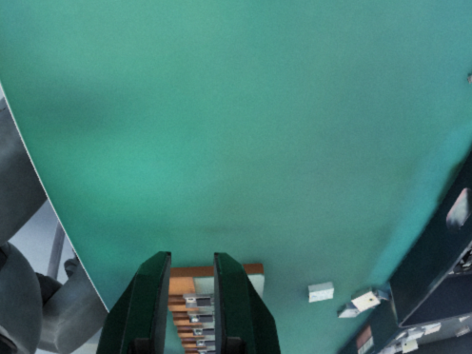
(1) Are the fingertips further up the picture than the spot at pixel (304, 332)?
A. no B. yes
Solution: B
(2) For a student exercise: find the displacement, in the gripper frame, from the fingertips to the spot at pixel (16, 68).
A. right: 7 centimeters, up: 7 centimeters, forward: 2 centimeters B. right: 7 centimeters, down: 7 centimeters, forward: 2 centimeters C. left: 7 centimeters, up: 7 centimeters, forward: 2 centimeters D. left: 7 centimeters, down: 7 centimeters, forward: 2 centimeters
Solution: C
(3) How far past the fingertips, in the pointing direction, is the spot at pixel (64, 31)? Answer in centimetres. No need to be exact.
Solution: 1 centimeter
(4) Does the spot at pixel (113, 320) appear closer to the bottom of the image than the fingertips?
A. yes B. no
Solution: A
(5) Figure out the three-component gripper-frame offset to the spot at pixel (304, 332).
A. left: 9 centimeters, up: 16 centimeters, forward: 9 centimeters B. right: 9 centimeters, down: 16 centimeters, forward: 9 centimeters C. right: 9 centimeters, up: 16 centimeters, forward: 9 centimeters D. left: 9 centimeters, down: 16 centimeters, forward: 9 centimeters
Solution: B
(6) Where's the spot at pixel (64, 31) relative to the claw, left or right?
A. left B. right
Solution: A
